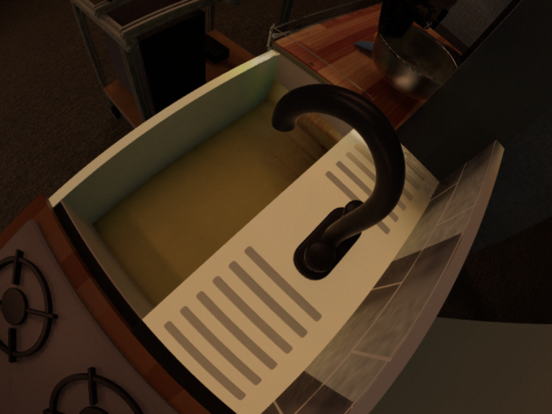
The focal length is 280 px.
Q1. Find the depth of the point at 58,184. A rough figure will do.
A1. 0.72 meters

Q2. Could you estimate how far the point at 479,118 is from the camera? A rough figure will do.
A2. 0.21 meters

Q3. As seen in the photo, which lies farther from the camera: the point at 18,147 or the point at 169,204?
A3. the point at 18,147

